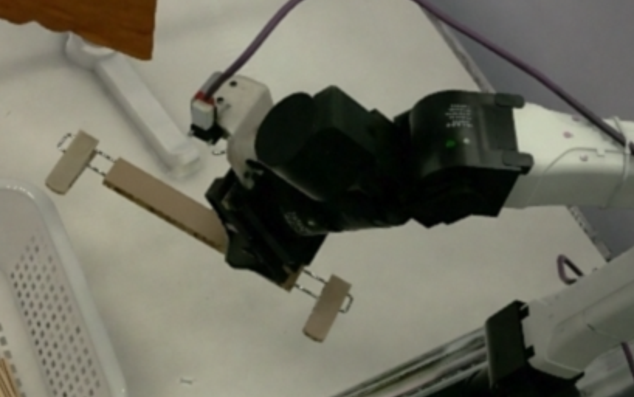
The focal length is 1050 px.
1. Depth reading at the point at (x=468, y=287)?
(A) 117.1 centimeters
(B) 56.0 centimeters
A
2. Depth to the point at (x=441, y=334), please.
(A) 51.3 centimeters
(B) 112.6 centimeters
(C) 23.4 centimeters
B
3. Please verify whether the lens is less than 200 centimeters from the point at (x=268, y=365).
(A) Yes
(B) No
A
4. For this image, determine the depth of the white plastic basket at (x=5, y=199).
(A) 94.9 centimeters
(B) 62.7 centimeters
A
